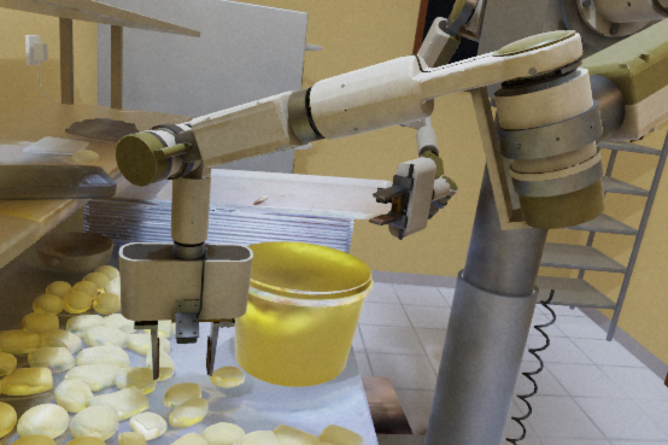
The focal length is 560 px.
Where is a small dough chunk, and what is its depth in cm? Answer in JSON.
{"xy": [175, 392], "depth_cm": 73.1}
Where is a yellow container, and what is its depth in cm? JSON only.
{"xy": [347, 273], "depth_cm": 83.7}
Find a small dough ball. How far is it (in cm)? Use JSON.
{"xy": [34, 421], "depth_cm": 63.1}
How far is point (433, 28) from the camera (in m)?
1.339
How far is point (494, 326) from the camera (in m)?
1.038
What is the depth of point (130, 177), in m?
0.551
